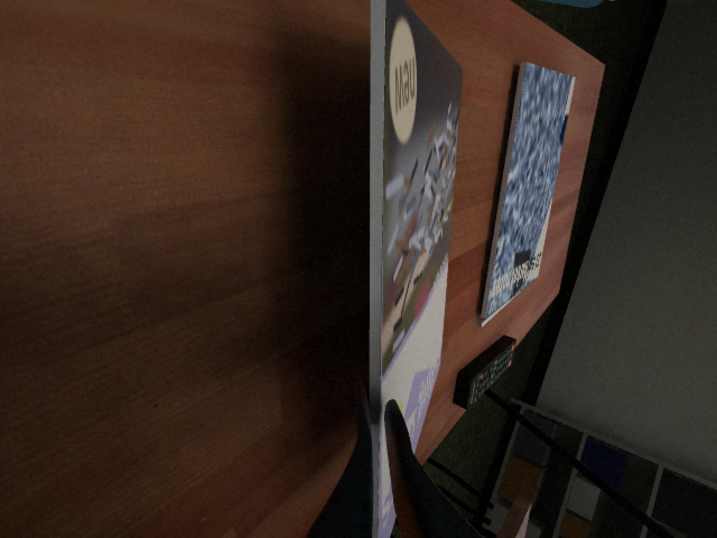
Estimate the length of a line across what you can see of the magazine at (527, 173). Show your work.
True size ~ 27.0 cm
Edges: (502, 308), (547, 68)
Apparent size = sqrt((547 - 502)**2 + (308 - 68)**2) = 244 px
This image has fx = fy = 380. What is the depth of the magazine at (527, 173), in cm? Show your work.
Distance from the camera = focal length * true size / apparent size = 380 * 27.0 / 244 = 42.0 cm
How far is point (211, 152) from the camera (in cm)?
14.8
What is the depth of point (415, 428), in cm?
26.0
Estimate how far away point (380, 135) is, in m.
0.120
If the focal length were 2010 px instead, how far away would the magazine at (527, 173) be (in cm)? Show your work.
Distance from the camera = focal length * true size / apparent size = 2010 * 27.0 / 244 = 222.4 cm
